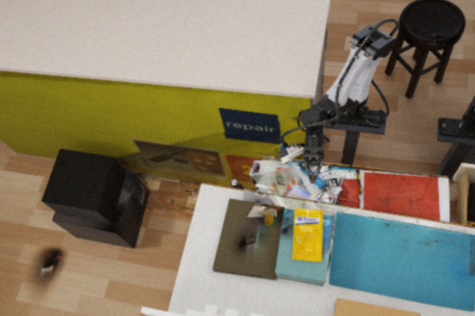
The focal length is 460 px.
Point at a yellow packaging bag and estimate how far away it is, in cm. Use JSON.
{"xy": [311, 251], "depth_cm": 141.4}
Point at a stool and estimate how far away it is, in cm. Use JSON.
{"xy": [442, 30], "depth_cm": 221.9}
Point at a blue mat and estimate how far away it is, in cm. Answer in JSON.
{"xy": [424, 253], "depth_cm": 145.7}
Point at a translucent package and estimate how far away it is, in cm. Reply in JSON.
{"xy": [273, 182], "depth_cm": 166.2}
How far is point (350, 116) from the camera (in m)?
1.69
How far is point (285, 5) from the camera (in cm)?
177.9
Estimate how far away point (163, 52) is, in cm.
174.1
